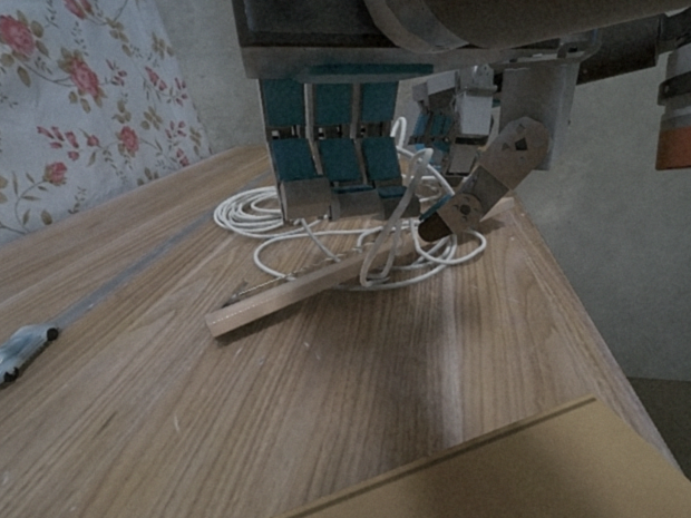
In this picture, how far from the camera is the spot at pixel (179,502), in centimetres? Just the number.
17.5
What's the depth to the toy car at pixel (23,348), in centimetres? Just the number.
28.6
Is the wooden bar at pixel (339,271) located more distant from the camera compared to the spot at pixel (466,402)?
Yes
